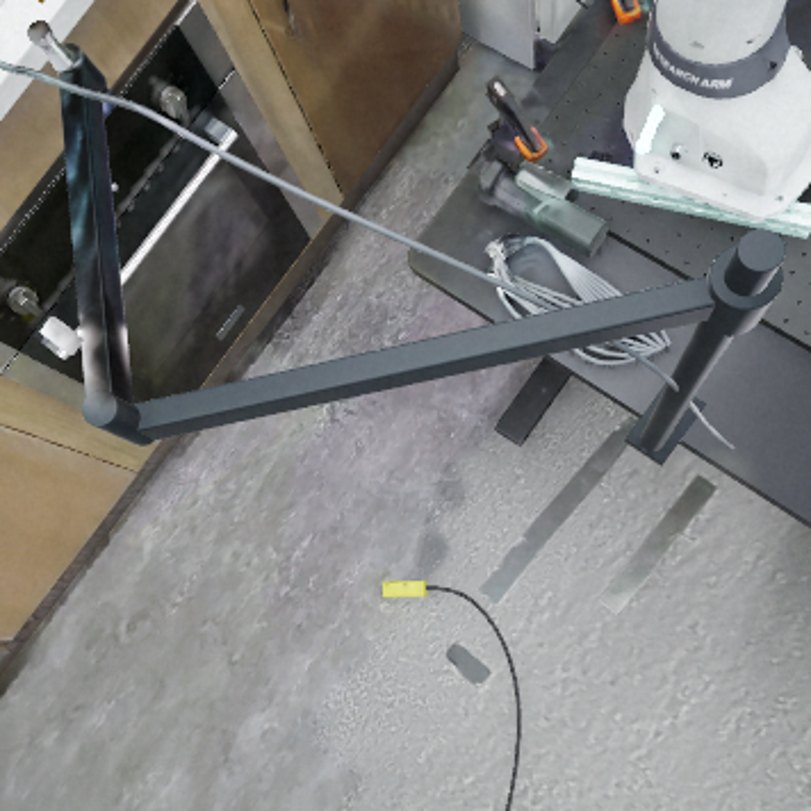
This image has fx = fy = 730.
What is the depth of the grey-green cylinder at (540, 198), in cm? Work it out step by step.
Physical size ≈ 15.8 cm
Endpoints: (487, 170), (605, 234)
Size in pixels = √((605 - 487)² + (234 - 170)²) = 134 px
Depth = focal length · physical size / size in pixels = 730 · 15.8 / 134 = 86.1 cm
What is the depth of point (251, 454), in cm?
168.0
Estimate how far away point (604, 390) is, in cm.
83.7
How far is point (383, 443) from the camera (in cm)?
163.8
